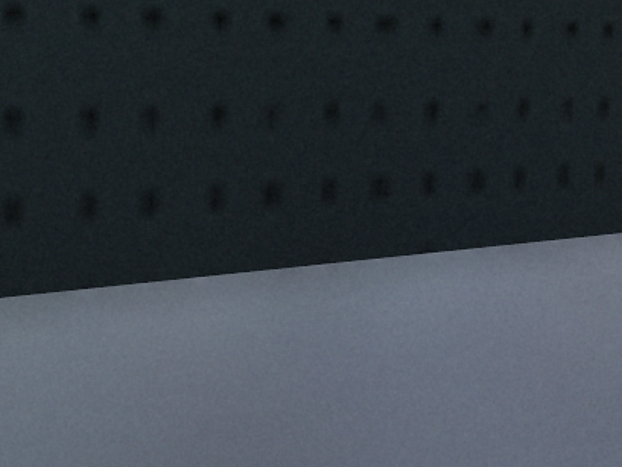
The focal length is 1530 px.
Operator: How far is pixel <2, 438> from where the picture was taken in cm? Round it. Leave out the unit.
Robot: 31
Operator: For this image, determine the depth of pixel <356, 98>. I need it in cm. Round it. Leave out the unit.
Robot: 54
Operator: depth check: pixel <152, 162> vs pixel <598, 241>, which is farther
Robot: pixel <598, 241>
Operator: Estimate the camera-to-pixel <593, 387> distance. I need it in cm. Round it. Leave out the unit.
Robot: 37
